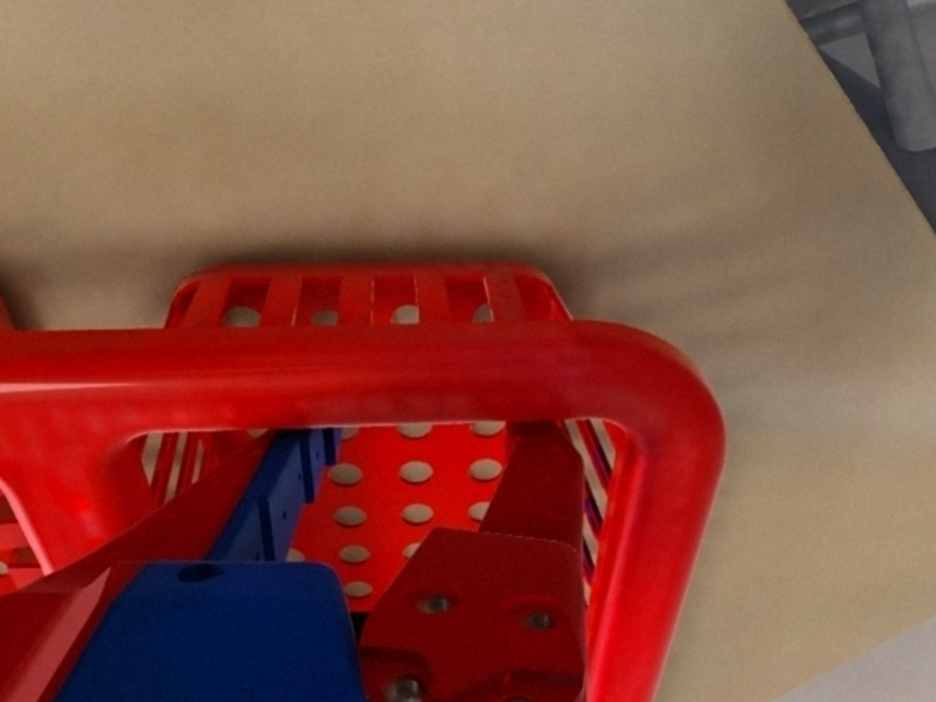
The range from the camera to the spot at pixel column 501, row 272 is 182 mm.
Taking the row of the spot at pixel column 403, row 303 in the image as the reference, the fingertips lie below it.
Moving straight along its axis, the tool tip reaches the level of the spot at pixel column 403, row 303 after 46 mm.
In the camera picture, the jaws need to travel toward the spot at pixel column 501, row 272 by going up.
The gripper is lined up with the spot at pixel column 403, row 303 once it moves 8 mm left and 4 mm up.
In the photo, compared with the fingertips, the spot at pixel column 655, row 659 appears lower.
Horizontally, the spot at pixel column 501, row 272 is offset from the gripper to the right.
